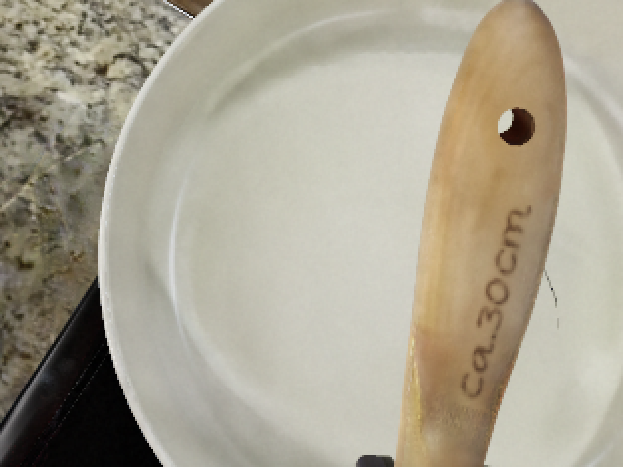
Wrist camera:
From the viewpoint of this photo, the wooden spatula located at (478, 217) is 12.3 centimeters away.
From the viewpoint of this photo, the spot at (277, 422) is 33.5 centimeters away.
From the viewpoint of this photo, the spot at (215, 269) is 34.1 centimeters away.
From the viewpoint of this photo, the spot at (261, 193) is 34.6 centimeters away.
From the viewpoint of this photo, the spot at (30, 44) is 41.3 centimeters away.
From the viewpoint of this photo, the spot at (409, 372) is 13.8 centimeters away.
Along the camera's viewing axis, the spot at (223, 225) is 34.3 centimeters out.
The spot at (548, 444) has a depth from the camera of 34.3 centimeters.
